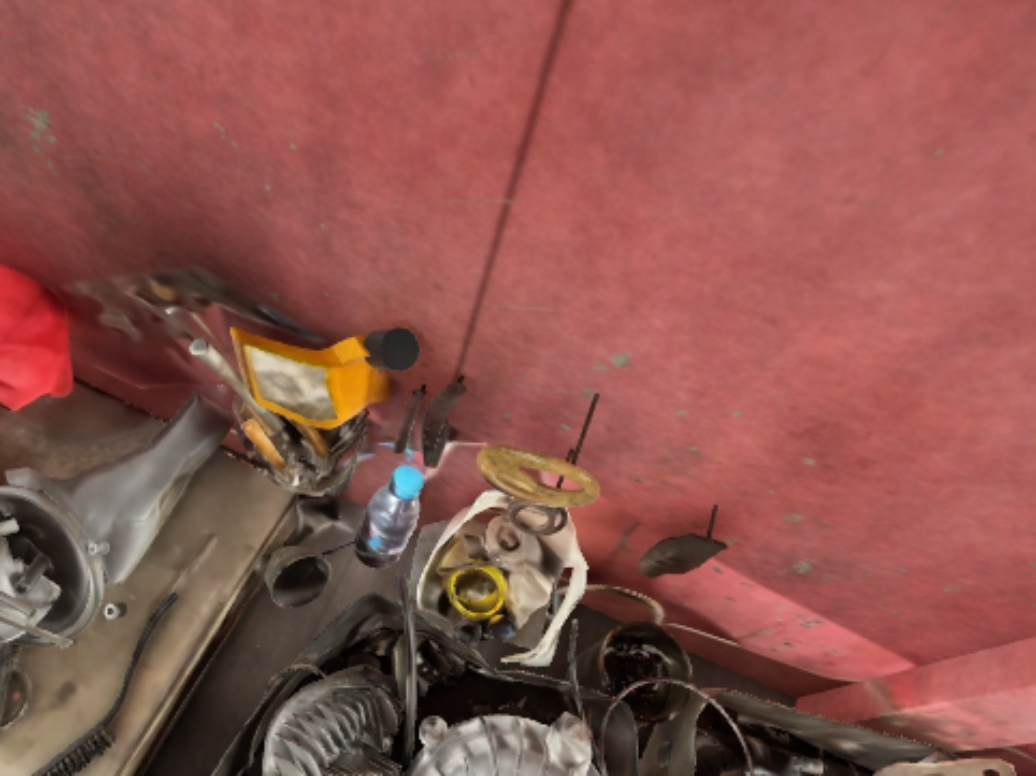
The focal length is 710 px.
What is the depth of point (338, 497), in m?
0.813
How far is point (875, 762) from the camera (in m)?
0.693
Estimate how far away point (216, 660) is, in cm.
70.7
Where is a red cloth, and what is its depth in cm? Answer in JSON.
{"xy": [9, 347], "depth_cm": 63.3}
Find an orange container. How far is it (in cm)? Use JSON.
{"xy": [334, 394], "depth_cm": 54.7}
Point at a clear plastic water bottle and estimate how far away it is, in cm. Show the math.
Location: (381, 527)
Opposite edges: (362, 518), (408, 541)
Size in the image = √((408 - 362)² + (541 - 518)²) = 51 px
Physical size ≈ 4.7 cm
Distance = focal length · physical size / size in the image = 710 · 4.7 / 51 = 65.4 cm
